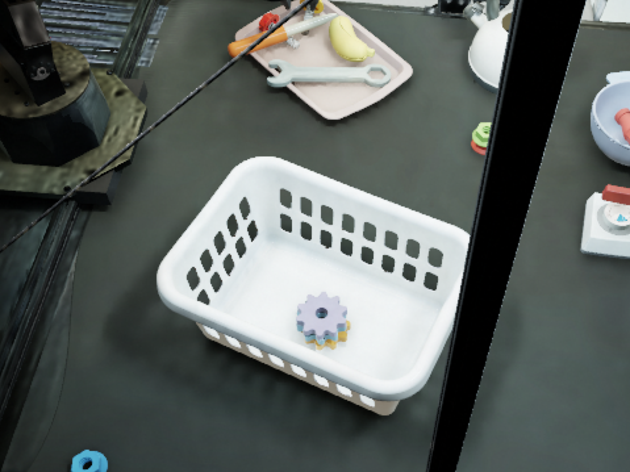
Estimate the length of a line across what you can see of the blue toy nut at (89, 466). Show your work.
Actual size ≈ 3.3 cm
Opposite edges: (71, 466), (107, 466)
Apparent size = 107 - 71 = 36 px
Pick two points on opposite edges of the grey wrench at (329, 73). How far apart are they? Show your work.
Actual size ≈ 14.4 cm
Opposite edges: (280, 73), (390, 74)
Apparent size = √((390 - 280)² + (74 - 73)²) = 110 px
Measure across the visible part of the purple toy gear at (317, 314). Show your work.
Actual size ≈ 4.8 cm
Opposite edges: (299, 313), (345, 318)
Apparent size = √((345 - 299)² + (318 - 313)²) = 46 px
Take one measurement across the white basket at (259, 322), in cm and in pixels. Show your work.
Actual size ≈ 20.3 cm
Opposite edges: (274, 368), (354, 188)
Apparent size = √((354 - 274)² + (368 - 188)²) = 197 px
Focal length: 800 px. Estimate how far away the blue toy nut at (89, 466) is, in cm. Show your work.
Distance = focal length · actual size / apparent size = 800 · 3.3 / 36 = 73.3 cm
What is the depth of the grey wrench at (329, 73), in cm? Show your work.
Distance = focal length · actual size / apparent size = 800 · 14.4 / 110 = 104.7 cm
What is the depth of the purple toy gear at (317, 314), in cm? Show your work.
Distance = focal length · actual size / apparent size = 800 · 4.8 / 46 = 83.5 cm
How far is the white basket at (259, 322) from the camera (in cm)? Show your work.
Distance = focal length · actual size / apparent size = 800 · 20.3 / 197 = 82.4 cm
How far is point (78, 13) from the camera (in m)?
1.125
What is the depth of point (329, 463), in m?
0.782
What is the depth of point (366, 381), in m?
0.701
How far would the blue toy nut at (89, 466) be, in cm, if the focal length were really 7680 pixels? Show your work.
Distance = focal length · actual size / apparent size = 7680 · 3.3 / 36 = 704.0 cm
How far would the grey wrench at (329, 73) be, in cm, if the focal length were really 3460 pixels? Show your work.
Distance = focal length · actual size / apparent size = 3460 · 14.4 / 110 = 452.9 cm
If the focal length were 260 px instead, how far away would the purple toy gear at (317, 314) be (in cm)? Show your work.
Distance = focal length · actual size / apparent size = 260 · 4.8 / 46 = 27.1 cm
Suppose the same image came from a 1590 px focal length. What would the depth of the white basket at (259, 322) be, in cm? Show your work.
Distance = focal length · actual size / apparent size = 1590 · 20.3 / 197 = 163.8 cm
